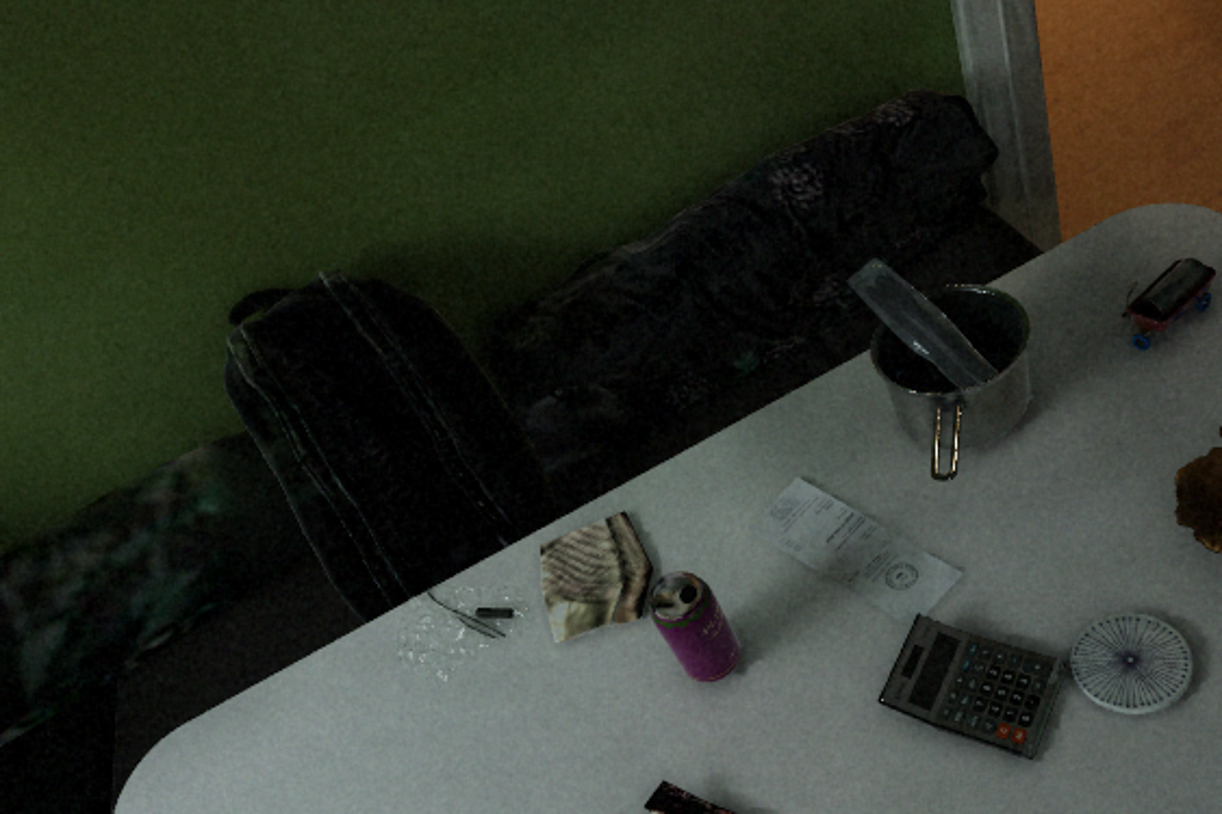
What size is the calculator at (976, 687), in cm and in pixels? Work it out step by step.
Physical size ≈ 14.5 cm
Opposite edges: (896, 661), (1050, 712)
Apparent size = √((1050 − 896)² + (712 − 661)²) = 162 px
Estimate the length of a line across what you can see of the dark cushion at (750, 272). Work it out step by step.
Physical size ≈ 28.1 cm
Opposite edges: (707, 195), (794, 349)
Apparent size = √((794 − 707)² + (349 − 195)²) = 177 px
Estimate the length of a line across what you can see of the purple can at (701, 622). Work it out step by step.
Physical size ≈ 6.4 cm
Opposite edges: (666, 642), (722, 611)
Apparent size = √((722 − 666)² + (642 − 611)²) = 64 px
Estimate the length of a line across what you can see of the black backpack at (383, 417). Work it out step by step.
Physical size ≈ 31.6 cm
Opposite edges: (276, 477), (479, 364)
Apparent size = √((479 − 276)² + (477 − 364)²) = 232 px
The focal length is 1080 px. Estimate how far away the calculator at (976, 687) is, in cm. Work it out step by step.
Distance = focal length × physical size / apparent size = 1080 × 14.5 / 162 = 96.7 cm
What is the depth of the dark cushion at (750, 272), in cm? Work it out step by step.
Distance = focal length × physical size / apparent size = 1080 × 28.1 / 177 = 171.5 cm
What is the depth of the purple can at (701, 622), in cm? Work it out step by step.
Distance = focal length × physical size / apparent size = 1080 × 6.4 / 64 = 108.0 cm
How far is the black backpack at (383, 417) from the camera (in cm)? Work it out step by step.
Distance = focal length × physical size / apparent size = 1080 × 31.6 / 232 = 147.1 cm
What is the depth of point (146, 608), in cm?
169.6
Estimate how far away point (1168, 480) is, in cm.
109.8
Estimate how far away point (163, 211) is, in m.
1.54
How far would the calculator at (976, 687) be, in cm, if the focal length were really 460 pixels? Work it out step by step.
Distance = focal length × physical size / apparent size = 460 × 14.5 / 162 = 41.2 cm
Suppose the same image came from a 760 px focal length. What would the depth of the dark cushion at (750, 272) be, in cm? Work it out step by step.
Distance = focal length × physical size / apparent size = 760 × 28.1 / 177 = 120.7 cm
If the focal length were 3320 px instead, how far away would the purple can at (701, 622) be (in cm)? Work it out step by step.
Distance = focal length × physical size / apparent size = 3320 × 6.4 / 64 = 332.0 cm
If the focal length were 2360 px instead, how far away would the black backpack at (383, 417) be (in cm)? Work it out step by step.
Distance = focal length × physical size / apparent size = 2360 × 31.6 / 232 = 321.4 cm
